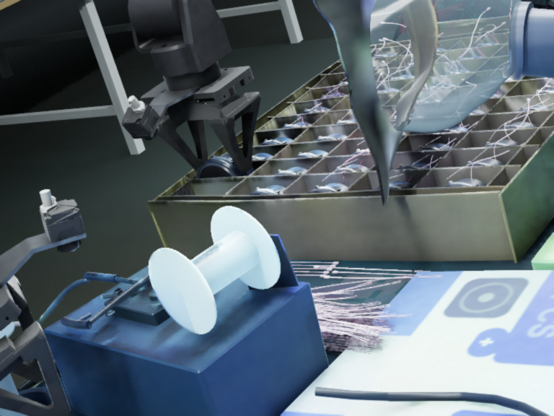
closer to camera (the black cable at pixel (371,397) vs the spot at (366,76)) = black cable at pixel (371,397)
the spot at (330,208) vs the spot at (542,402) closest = spot at (542,402)
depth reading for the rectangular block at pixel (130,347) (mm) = 908
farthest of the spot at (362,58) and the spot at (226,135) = spot at (226,135)
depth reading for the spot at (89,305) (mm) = 1008
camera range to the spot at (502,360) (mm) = 880
